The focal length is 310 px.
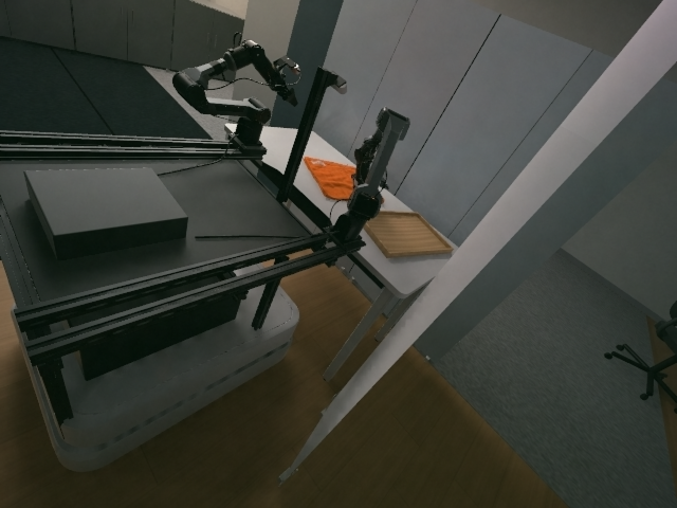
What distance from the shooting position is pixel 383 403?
1555mm

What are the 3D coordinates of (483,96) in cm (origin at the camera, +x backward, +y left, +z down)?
(-137.8, -65.2, -70.4)

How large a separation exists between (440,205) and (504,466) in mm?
1364

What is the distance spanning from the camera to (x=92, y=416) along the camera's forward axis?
79.7 cm

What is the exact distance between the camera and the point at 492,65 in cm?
133.3

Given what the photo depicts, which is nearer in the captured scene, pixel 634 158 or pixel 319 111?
pixel 634 158

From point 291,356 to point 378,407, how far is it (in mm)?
501

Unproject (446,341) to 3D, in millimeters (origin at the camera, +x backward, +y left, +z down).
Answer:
(-1767, -623, 502)

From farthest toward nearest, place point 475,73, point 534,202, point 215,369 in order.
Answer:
point 475,73, point 215,369, point 534,202

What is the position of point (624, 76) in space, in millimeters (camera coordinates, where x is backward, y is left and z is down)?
(-425, -395, -245)

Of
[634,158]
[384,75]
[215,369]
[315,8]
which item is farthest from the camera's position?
[315,8]

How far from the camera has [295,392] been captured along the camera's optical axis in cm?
142.2

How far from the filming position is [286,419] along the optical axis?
131.7cm

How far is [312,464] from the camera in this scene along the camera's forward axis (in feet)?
4.039

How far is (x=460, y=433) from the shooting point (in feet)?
5.259

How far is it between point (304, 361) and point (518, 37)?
171.6cm

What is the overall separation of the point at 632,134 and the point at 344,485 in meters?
1.688

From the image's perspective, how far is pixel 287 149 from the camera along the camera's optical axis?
1539mm

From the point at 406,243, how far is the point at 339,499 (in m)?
1.025

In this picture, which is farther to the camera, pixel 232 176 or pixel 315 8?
pixel 315 8

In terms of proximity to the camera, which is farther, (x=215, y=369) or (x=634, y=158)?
(x=634, y=158)

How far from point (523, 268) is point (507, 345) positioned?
117.6 cm

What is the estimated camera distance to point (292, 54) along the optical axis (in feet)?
6.654
